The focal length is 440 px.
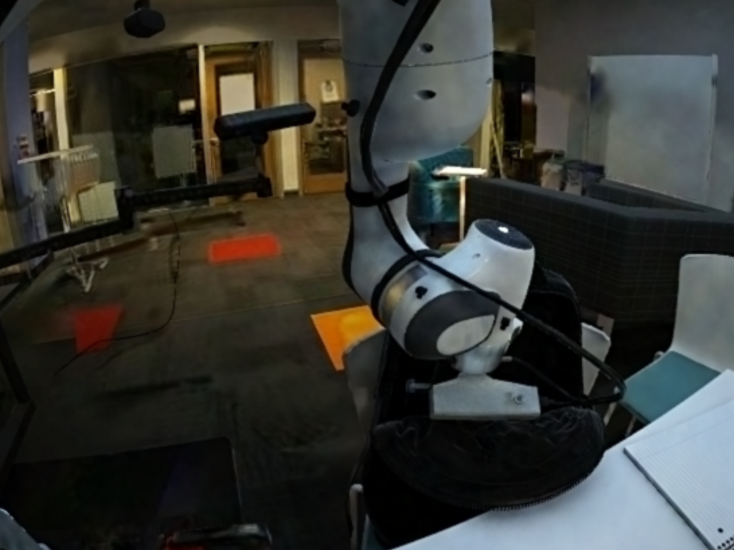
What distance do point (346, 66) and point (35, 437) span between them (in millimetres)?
2014

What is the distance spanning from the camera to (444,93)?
261 millimetres

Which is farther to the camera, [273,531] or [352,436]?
[352,436]

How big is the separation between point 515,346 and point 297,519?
0.939 meters

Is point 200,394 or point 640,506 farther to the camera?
point 200,394

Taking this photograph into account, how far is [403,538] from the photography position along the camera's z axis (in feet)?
1.934

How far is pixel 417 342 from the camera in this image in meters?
0.411

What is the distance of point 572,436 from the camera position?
44.6cm

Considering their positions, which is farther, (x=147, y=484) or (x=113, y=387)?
(x=113, y=387)

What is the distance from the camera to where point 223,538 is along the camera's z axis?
1.039 ft

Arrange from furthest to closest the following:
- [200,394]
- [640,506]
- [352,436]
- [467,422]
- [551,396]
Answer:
1. [200,394]
2. [352,436]
3. [551,396]
4. [467,422]
5. [640,506]

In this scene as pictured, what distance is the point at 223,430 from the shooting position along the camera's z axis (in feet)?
5.153

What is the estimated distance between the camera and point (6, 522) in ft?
0.592

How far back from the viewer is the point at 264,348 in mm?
2166

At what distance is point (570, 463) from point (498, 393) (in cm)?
12.0

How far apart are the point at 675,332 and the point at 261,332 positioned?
1.968 m

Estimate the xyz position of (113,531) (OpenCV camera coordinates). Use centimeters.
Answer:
(-25.5, 25.3, 33.0)

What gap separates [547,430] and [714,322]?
3.303 feet

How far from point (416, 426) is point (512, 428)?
0.128 m

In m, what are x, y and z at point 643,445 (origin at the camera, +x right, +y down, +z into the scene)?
(0.366, 0.226, 0.466)

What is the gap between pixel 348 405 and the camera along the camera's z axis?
1725 mm

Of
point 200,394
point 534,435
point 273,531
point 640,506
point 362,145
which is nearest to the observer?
point 362,145

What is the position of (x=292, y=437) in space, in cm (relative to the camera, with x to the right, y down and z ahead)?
(-28.3, 60.8, 154.3)
